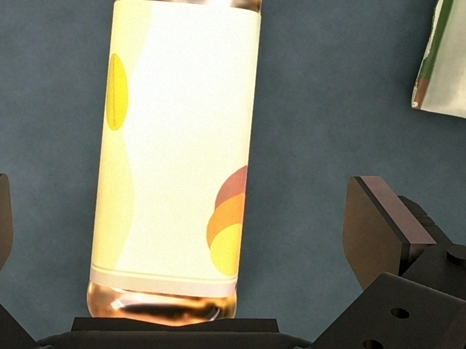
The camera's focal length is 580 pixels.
Q1. Estimate depth: the drink bottle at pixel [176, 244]. [m] Reply in plain English.
A1. About 0.218 meters.

Q2. In the wrist view, how should the gripper be shifted to sit in line with the drink bottle, in m? Reply in plain English.
A2. 0.001 meters left and 0.043 meters down, then it's aligned.

Q3. remaining fingertip advance to the spot at pixel [224, 198], in m? Reply in plain English.
A3. 0.058 meters in the pointing direction.

Q4. Test item: indicate whether the spot at pixel [224, 198] is located left or right of the gripper. Reply in plain English.
A4. Right.

